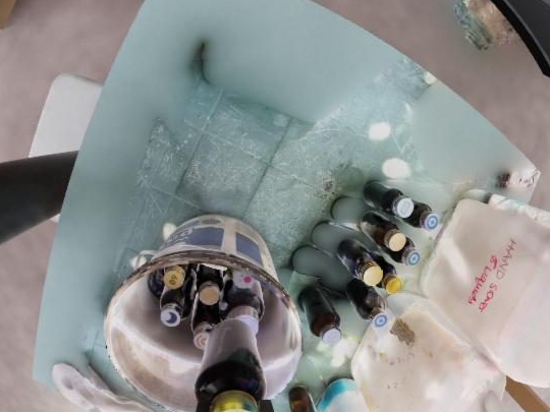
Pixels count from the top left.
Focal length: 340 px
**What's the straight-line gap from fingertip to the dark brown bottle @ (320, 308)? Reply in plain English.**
My estimate: 34.2cm.

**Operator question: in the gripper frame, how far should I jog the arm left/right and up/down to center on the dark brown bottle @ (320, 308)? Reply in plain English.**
It's 13.8cm to the right and 5.9cm down.

